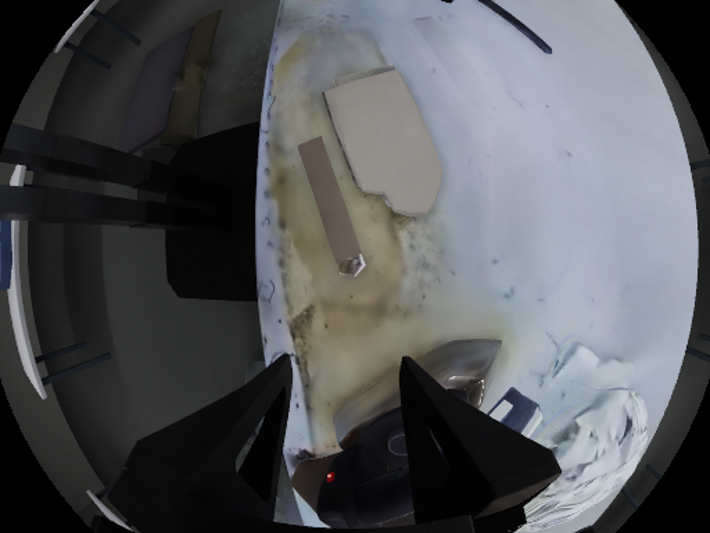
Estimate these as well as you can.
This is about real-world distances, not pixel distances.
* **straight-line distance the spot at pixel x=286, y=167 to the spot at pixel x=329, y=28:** 0.193 m
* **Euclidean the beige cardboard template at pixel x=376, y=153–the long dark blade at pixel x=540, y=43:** 0.290 m
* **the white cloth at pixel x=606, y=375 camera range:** 0.184 m
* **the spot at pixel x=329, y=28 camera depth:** 0.212 m
